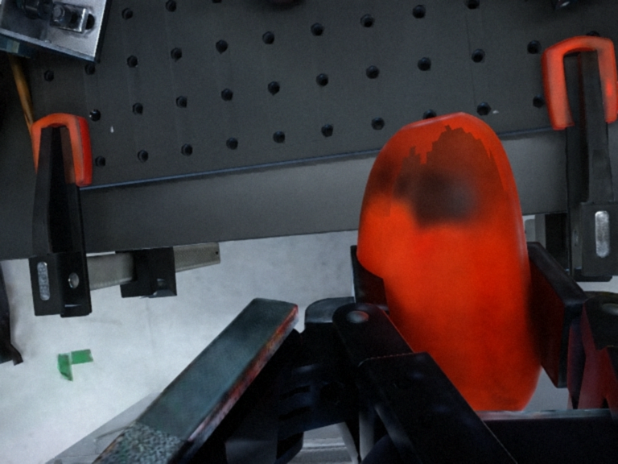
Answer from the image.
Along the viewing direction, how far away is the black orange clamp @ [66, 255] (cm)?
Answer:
Roughly 32.3 cm
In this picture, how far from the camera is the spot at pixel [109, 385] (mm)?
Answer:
Roughly 1157 mm
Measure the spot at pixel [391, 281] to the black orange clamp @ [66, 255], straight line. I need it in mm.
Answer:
Roughly 227 mm
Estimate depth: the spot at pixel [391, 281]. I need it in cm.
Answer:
Roughly 14.8 cm
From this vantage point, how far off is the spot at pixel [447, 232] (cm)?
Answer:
Roughly 13.9 cm
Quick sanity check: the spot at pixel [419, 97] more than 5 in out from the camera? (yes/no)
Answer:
Yes
